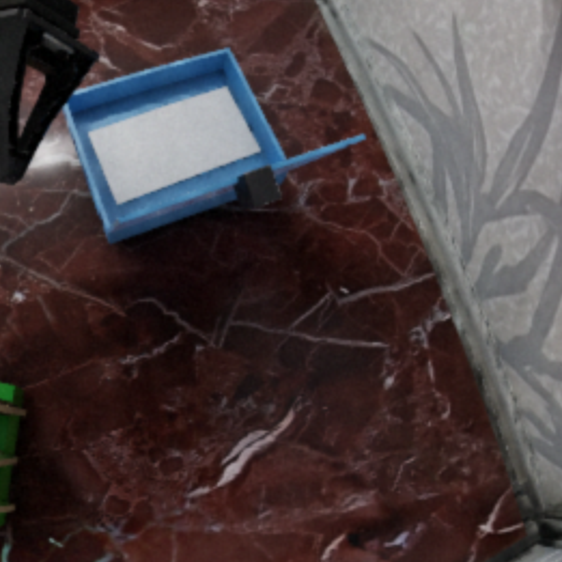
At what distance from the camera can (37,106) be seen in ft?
0.856

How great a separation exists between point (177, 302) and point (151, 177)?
111 millimetres

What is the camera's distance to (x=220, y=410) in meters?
0.460

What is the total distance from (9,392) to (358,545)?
0.996 feet

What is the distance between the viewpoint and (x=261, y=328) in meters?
0.485

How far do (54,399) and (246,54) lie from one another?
377 mm

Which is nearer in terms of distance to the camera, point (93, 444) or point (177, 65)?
point (93, 444)

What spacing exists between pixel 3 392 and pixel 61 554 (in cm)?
13.7

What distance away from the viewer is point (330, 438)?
473 mm

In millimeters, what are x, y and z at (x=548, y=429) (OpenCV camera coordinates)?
(268, 156, 532)

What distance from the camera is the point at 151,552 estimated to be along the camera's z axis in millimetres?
417

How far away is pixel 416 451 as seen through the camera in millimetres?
486

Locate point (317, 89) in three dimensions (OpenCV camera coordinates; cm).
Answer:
(3.8, -19.3, 56.2)

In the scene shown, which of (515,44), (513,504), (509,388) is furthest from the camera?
(509,388)

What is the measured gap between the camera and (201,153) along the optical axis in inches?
19.82

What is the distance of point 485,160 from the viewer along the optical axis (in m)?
0.522

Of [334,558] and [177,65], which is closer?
[334,558]
